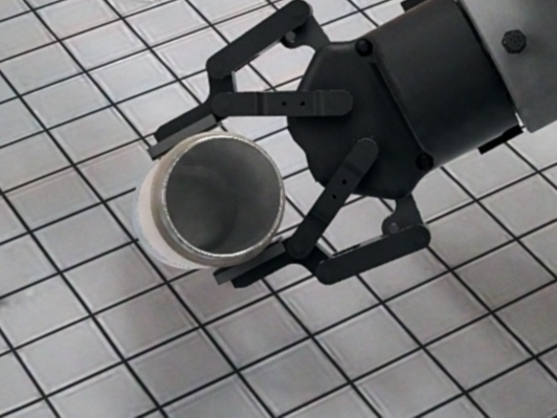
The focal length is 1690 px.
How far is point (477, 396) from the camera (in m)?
0.888
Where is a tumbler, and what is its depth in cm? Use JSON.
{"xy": [179, 209], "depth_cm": 92.4}
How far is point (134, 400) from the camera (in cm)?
88.3
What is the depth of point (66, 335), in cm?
91.7
